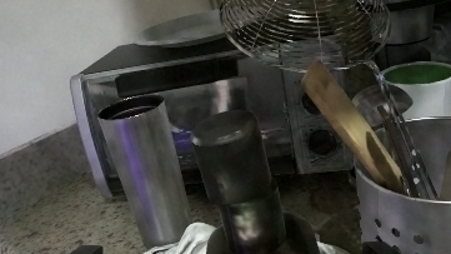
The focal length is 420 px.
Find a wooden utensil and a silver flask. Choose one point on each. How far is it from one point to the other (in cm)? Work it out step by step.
Wooden utensil: pixel (315, 75), depth ≈ 25.7 cm
Silver flask: pixel (155, 215), depth ≈ 51.6 cm
Difference across the image ≈ 20.3 cm
Depth difference = 51.6 − 25.7 = 25.9 cm
Straight-line distance = √(difference across the image² + depth difference²) = √(20.3² + 25.9²) = 32.9 cm
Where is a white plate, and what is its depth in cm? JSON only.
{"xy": [185, 30], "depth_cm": 75.4}
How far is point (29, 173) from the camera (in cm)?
71.3
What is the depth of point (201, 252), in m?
0.47
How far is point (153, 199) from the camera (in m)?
0.51
